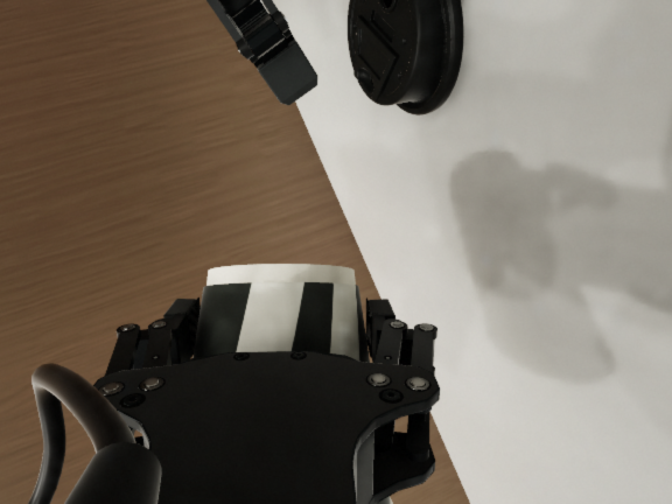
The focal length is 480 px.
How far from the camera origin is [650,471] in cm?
20.5

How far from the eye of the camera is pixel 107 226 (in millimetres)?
424

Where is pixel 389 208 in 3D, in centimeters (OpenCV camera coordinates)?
(3.9, -3.3, 36.1)

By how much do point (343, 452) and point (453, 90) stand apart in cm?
19.3

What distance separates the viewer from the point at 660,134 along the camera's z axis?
5.97 inches

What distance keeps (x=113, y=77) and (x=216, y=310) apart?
0.39 meters

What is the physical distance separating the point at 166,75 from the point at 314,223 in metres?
0.21

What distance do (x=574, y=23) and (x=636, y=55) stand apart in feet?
0.08

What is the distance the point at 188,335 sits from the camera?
17.6cm

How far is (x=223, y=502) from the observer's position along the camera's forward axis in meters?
0.09

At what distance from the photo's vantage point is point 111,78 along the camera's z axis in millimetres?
464

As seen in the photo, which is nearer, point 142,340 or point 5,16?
point 142,340

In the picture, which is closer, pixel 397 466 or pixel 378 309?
pixel 397 466

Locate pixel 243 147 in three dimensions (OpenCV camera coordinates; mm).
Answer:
(-91, -102, 469)

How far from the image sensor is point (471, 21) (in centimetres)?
21.1

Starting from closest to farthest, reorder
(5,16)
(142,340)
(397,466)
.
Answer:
(397,466) → (142,340) → (5,16)

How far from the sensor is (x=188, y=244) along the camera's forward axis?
43.3 centimetres
